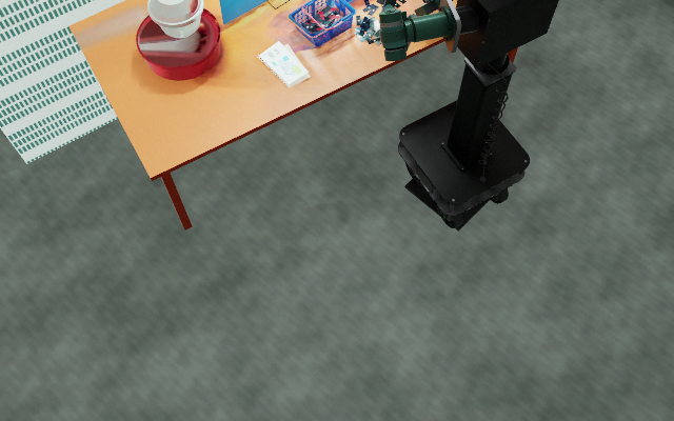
Input: please estimate depth for the red tub at [166, 62]
In feet, please. Reply in plain English.
Output: The depth of the red tub at [166, 62] is 10.0 feet.
Input: Does the white spiral bound stationery at [288, 63] appear closer to the camera than point [497, 58] in this picture? True or false?
Output: false
Input: Give the depth of the blue basket at [333, 35] relative to the camera. In feet, please. Reply in plain English.
Output: Judging by eye, the blue basket at [333, 35] is 10.6 feet from the camera.
Input: What distance separates point [435, 168] from the camera? In feet, please. Reply in plain English.
Output: The camera is separated from point [435, 168] by 10.9 feet.
